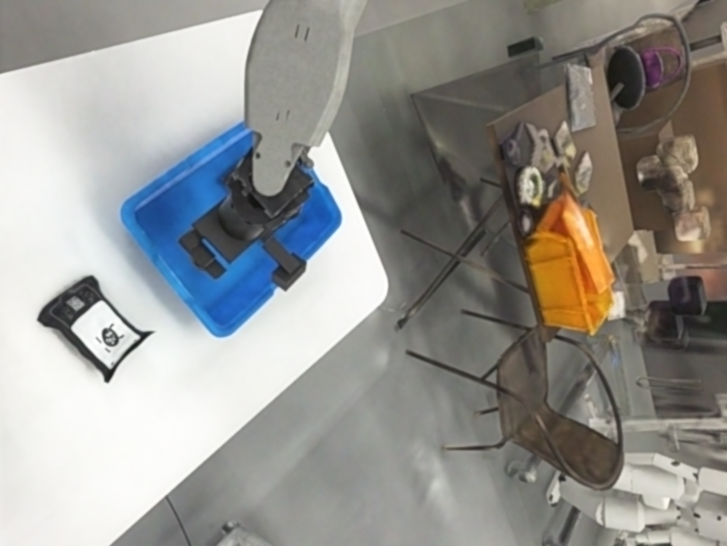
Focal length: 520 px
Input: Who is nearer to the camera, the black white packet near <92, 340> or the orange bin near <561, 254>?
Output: black white packet
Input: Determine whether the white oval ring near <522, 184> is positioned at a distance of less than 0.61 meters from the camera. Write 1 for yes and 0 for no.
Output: 0
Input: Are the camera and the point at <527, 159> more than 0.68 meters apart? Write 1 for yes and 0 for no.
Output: 1
